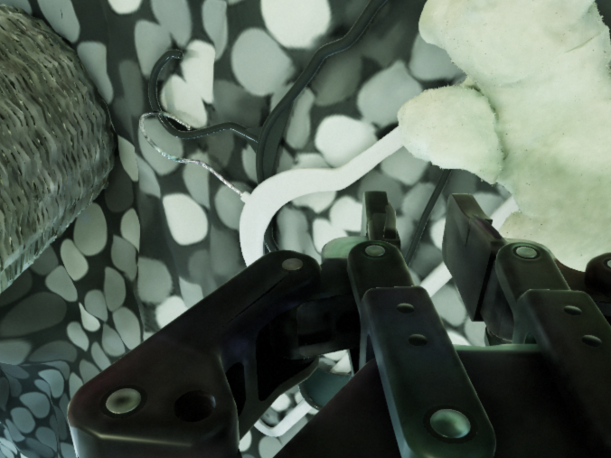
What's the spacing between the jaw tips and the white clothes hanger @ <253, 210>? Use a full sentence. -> The Euclidean distance from the gripper fingertips to the white clothes hanger @ <253, 210> is 25.7 centimeters.
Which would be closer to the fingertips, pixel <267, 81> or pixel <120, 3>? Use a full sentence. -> The hand is nearer to either pixel <267, 81> or pixel <120, 3>, and that one is pixel <267, 81>.
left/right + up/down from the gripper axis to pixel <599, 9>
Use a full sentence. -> In the gripper's frame, pointing the fingers straight at pixel <599, 9> calls for a shift of 11.1 centimeters right and 4.7 centimeters up.
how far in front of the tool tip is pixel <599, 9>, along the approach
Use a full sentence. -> Only counting the approach direction, pixel <599, 9> is forward of the fingertip plane by 14.3 centimeters.
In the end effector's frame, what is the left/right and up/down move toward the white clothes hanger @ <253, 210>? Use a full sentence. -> The in-plane displacement from the gripper axis to the white clothes hanger @ <253, 210> amounts to 7.6 centimeters left and 9.5 centimeters down.
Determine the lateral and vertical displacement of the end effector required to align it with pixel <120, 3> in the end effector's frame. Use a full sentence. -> Aligning the claw with pixel <120, 3> in the gripper's own frame takes 16.8 centimeters left and 4.0 centimeters up.
